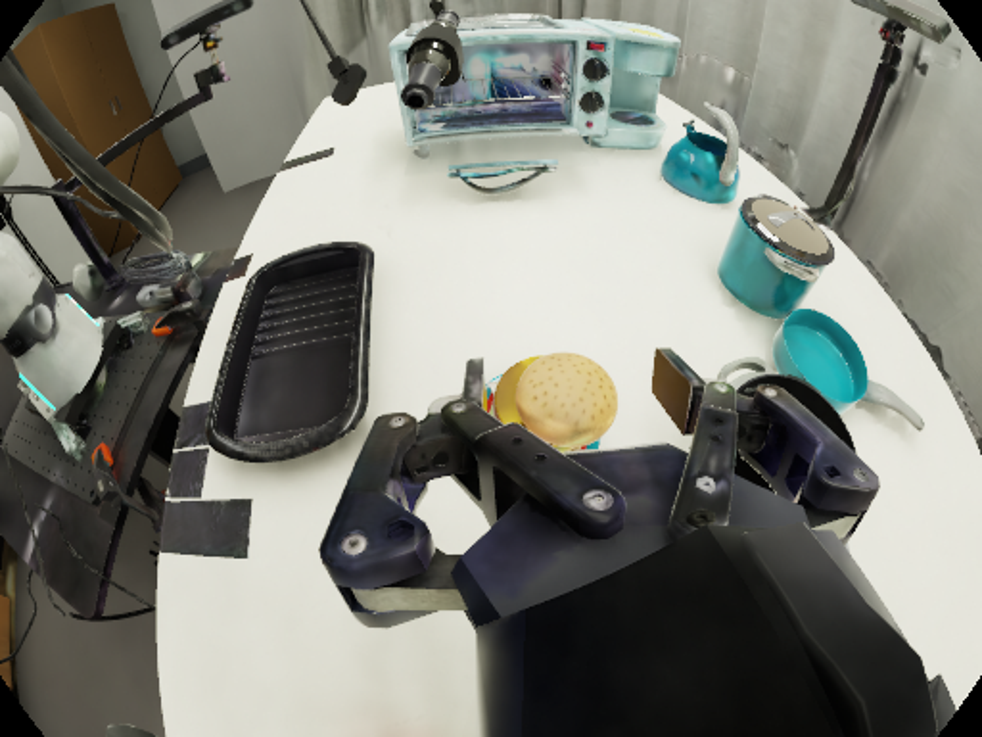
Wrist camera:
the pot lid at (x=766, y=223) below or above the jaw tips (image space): above
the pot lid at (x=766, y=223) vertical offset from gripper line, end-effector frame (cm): up: 6.9
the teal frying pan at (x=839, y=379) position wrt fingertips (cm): right: 32.5, down: 6.5 and forward: 10.5
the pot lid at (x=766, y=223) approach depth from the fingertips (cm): 17.3
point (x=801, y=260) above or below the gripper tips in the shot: above
